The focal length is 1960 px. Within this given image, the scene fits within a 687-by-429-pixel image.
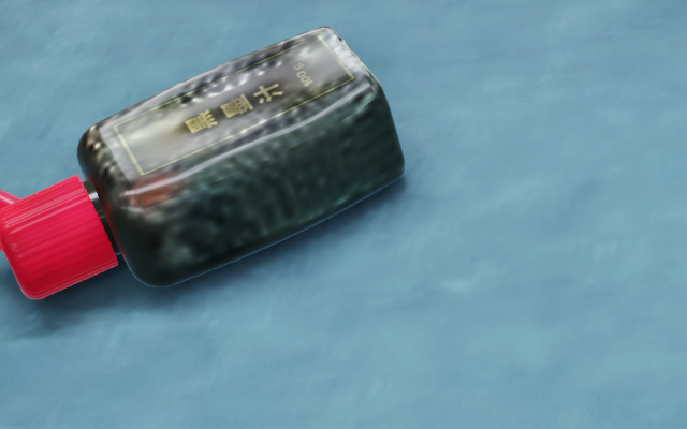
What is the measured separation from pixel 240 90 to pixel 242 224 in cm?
3.8

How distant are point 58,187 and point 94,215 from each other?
14mm

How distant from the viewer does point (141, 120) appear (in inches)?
20.07

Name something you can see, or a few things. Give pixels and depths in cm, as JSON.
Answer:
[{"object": "black bottle", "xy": [215, 188], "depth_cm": 48.7}]

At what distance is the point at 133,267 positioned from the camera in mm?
497

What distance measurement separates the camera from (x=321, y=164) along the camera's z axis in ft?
1.622

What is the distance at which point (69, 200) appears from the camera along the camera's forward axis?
19.55 inches

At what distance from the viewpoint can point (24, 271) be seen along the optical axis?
0.493 metres

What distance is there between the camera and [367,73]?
1.642ft

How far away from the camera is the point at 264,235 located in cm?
49.8

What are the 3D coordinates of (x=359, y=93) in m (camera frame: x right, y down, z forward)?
(0.004, -0.031, 0.496)

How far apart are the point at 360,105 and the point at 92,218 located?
0.073m

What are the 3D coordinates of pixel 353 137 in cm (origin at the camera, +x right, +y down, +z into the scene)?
(0.3, -1.9, 49.6)

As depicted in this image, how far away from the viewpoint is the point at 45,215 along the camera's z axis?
0.495 meters

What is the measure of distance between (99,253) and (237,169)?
0.141ft
